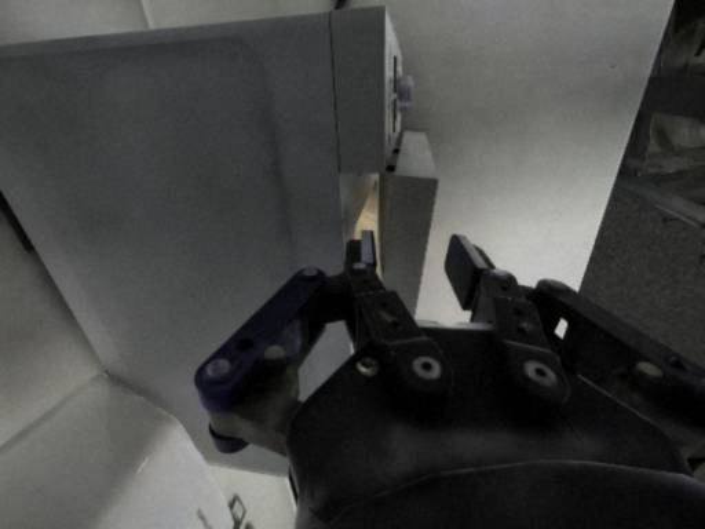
Alignment to point (590, 29), two components please: lateral and vertical. Use cm. Reply in plain English.
Shift 21.0 centimeters right and 12.7 centimeters up.
Shift the hand to face point (459, 313): how much over and up or down? Use cm. Reply in plain English.
Shift it 14.0 centimeters right and 25.2 centimeters down.
to point at point (412, 278) how must the gripper move in left right and up down
Use cm. Reply in plain English.
Go 0.9 centimeters right and 3.9 centimeters down.
Point (459, 313) — how far ahead of the fingertips along the approach axis? Use cm. Reply in plain English.
About 26.4 centimeters, forward only.
Give the along-axis distance from the fingertip plane to point (412, 278). Use cm. Reply in plain English.
Close to 3.1 centimeters.
How far forward until the jaws are level with point (590, 29)? Use cm. Reply in plain English.
25.9 centimeters along the approach axis.
